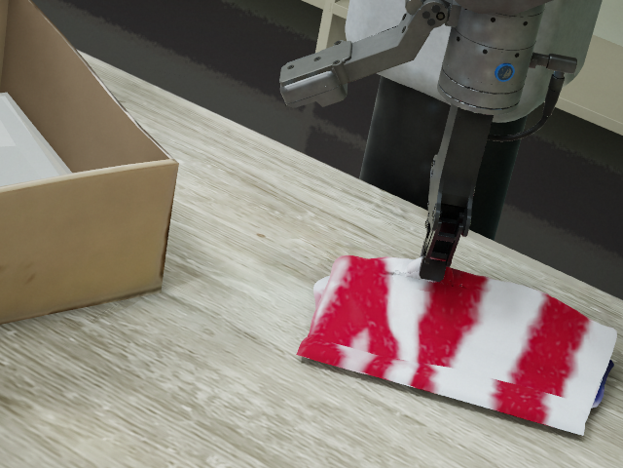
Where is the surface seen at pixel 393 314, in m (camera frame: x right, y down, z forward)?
(0.059, 0.058, 1.164)

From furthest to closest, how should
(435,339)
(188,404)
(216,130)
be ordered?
1. (216,130)
2. (435,339)
3. (188,404)

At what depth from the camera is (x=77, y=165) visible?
1.263m

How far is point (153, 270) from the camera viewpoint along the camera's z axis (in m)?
1.156

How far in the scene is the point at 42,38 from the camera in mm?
1283

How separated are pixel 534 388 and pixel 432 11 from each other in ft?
0.905

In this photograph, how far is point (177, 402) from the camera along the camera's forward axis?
1.069 metres

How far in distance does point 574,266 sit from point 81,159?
1872mm

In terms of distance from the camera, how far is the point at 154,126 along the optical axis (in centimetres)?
137.9

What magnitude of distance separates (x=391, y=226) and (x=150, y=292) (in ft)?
0.766

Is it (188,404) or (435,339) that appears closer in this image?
(188,404)

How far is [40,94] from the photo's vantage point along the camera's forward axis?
4.281ft

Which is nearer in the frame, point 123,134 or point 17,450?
point 17,450

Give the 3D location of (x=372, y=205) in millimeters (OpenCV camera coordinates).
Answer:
(50, -24, 1328)

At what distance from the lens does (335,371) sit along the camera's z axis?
1.127 metres

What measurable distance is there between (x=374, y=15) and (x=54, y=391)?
430 mm

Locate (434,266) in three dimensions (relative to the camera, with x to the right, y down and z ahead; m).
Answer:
(0.089, 0.024, 1.163)

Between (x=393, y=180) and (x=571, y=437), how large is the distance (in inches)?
13.36

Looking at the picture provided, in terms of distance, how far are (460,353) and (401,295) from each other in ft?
0.204

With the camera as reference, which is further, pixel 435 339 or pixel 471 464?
pixel 435 339

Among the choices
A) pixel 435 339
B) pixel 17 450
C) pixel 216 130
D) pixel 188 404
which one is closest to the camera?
pixel 17 450

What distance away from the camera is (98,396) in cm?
106.1

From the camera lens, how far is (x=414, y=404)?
1111 millimetres
